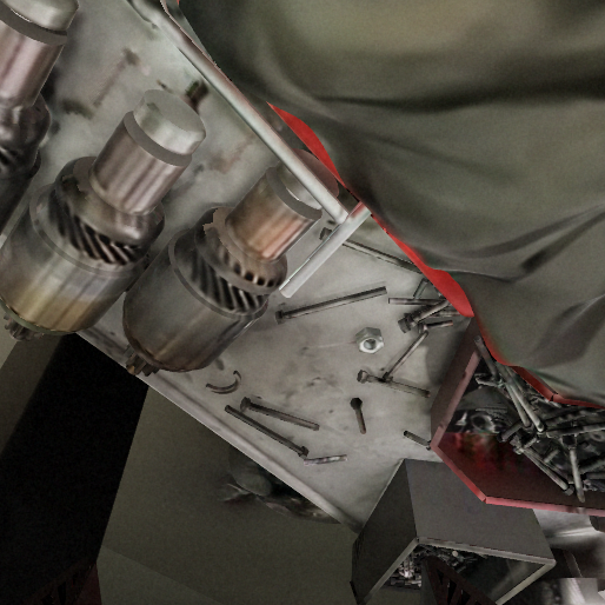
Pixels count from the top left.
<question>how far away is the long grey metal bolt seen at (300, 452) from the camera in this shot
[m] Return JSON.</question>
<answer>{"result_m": 0.397}</answer>
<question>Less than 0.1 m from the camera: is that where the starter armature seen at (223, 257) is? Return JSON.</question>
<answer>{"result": false}</answer>
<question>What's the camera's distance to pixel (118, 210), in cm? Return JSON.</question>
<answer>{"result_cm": 21.8}</answer>
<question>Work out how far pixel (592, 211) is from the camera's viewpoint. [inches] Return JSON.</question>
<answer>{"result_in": 3.9}</answer>
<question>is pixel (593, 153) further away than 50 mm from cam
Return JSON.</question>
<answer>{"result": true}</answer>
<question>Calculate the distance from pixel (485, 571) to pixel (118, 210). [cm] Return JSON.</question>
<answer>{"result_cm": 41.2}</answer>
